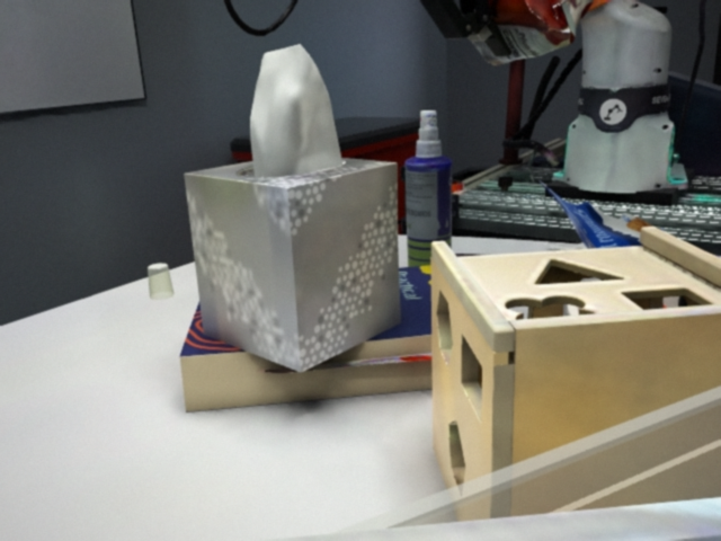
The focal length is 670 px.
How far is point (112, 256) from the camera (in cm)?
205.4
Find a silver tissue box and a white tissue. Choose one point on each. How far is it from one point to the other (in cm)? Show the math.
Silver tissue box: at (269, 244), depth ≈ 45.0 cm
White tissue: at (301, 138), depth ≈ 46.6 cm
Offset across the image ≈ 7.6 cm
Depth offset = 46.6 - 45.0 = 1.6 cm
Distance = sqrt(offset across the image^2 + depth offset^2) = sqrt(7.6^2 + 1.6^2) = 7.8 cm
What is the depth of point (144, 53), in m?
2.047
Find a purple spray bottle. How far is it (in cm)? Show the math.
Pixel: (427, 194)
Edges: (405, 188), (451, 188)
Size in pixels = 451 - 405 = 46 px
True size ≈ 5.0 cm
Depth = focal length * true size / size in pixels = 670 * 5.0 / 46 = 72.8 cm
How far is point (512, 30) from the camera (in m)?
0.566
